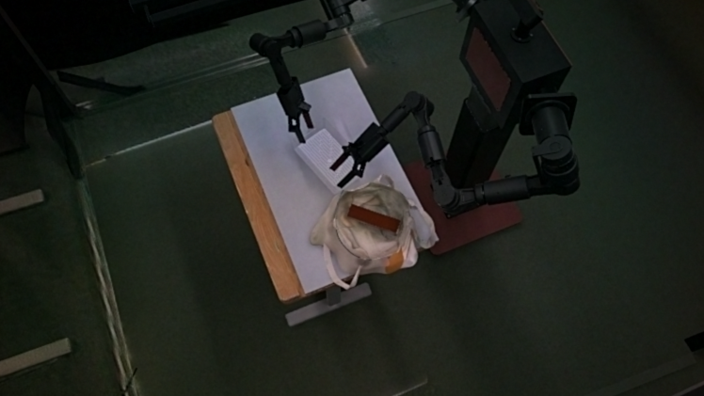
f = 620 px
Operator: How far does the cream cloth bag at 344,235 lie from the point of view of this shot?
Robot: roughly 6.9ft
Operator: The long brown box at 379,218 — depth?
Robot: roughly 6.9ft
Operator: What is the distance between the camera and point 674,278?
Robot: roughly 9.2ft
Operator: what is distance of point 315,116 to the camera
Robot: roughly 7.8ft
